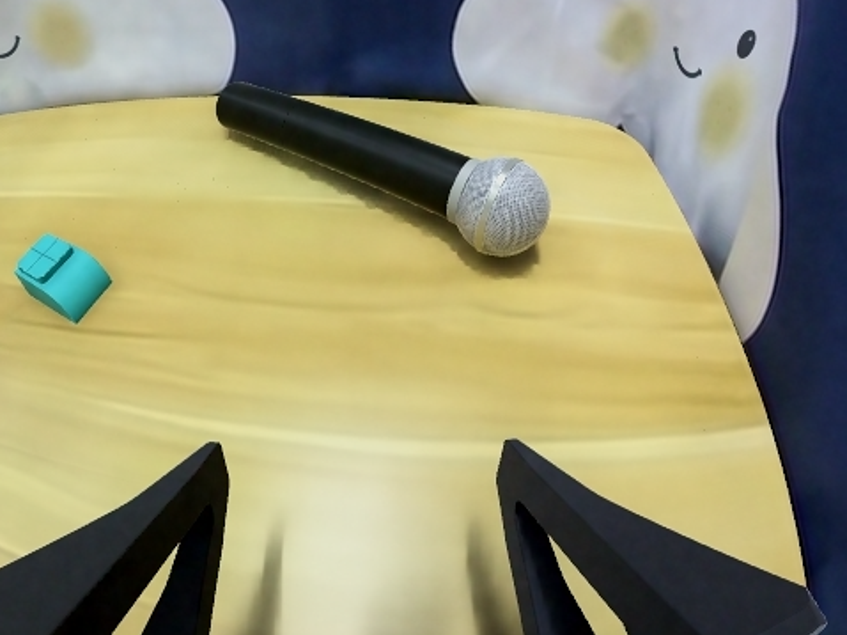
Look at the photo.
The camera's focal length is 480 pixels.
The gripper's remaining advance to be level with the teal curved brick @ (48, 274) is 11.4 cm.
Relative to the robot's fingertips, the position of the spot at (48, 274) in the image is higher.
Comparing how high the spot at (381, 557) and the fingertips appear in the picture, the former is lower.
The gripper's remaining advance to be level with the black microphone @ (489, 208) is 12.7 cm.
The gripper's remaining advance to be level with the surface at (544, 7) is 27.3 cm.
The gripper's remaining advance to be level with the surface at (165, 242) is 16.3 cm.
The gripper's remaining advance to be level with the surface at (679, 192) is 23.8 cm.
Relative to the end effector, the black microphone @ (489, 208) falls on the right.
